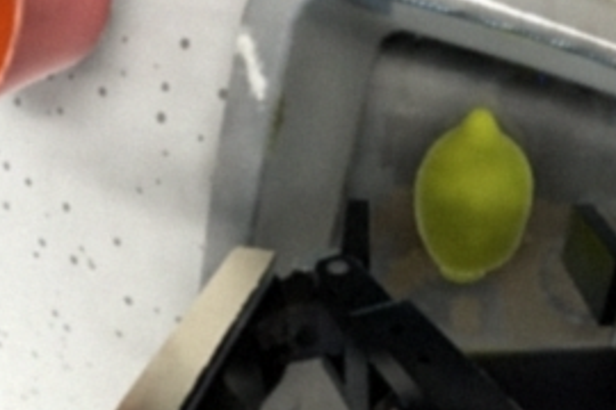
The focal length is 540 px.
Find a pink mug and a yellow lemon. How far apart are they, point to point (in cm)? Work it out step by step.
Pink mug: at (35, 10), depth ≈ 10.0 cm
Yellow lemon: at (459, 203), depth ≈ 16.0 cm
Offset in the image plane ≈ 11.0 cm
Depth offset = 16.0 − 10.0 = 6.0 cm
Distance = √(offset in the image plane² + depth offset²) = √(11.0² + 6.0²) = 12.5 cm
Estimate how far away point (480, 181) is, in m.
0.16
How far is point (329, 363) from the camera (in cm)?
12.0
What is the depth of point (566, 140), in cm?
18.6
